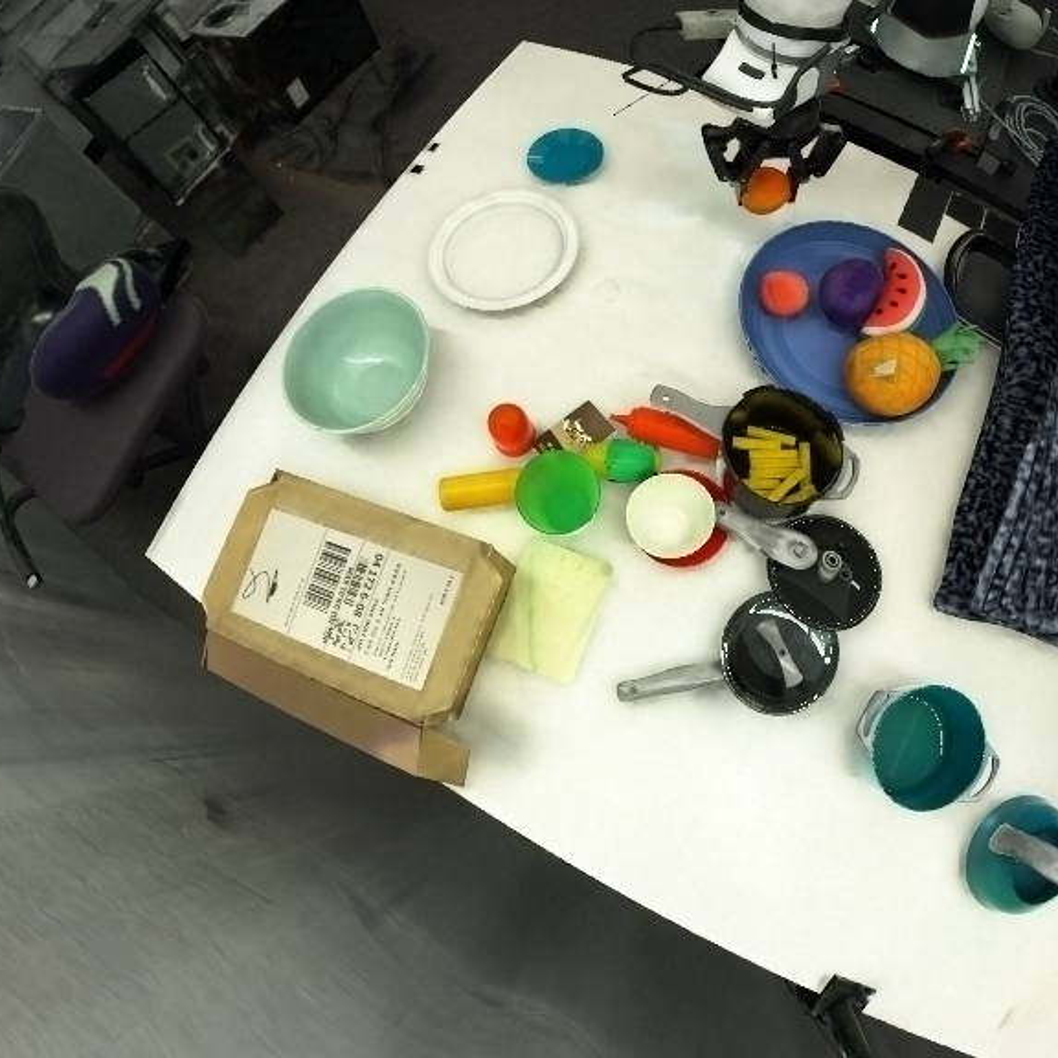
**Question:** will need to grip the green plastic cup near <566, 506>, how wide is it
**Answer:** roughly 0.080 meters

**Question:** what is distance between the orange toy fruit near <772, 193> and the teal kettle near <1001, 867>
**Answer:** About 0.685 meters apart.

